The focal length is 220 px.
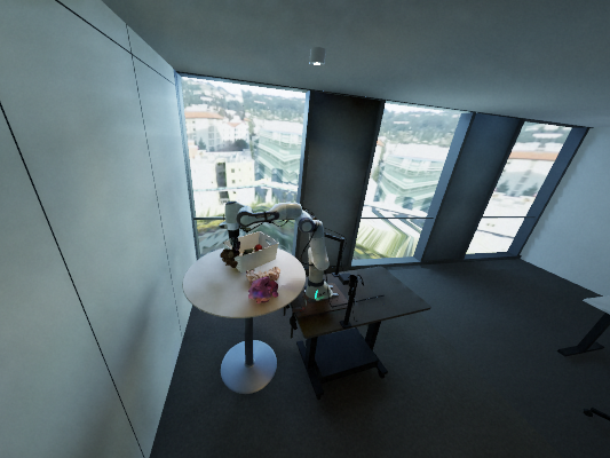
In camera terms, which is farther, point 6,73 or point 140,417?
point 140,417

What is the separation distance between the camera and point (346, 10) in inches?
38.75

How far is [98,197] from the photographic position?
94.9 cm

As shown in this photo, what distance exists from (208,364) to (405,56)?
117.12 inches

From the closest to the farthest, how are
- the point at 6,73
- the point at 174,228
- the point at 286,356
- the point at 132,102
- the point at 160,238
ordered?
the point at 6,73, the point at 132,102, the point at 160,238, the point at 174,228, the point at 286,356

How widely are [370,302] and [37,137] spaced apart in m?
2.019

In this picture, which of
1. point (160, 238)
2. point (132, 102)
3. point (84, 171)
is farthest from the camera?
point (160, 238)

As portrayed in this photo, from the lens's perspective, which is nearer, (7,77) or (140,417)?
(7,77)

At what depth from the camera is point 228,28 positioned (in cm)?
119.9

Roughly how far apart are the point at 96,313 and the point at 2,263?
18.88 inches

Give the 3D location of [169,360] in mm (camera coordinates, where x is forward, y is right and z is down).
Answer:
(1846, -1208, 1167)

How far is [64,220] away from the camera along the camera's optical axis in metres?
0.756

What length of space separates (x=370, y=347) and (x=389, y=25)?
2.504 metres

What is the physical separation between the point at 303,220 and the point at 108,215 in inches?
40.74

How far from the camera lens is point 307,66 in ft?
5.865

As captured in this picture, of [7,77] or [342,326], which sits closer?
[7,77]

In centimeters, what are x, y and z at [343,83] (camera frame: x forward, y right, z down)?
(221.3, 37.9, -146.9)

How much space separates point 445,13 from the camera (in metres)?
0.968

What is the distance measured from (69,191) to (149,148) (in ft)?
2.861

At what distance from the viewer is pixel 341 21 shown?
1071 mm

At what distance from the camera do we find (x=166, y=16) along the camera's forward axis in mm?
1109

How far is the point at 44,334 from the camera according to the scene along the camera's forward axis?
0.666m

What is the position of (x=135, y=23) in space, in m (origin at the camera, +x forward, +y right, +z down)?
(1.202, -0.992, -1.193)
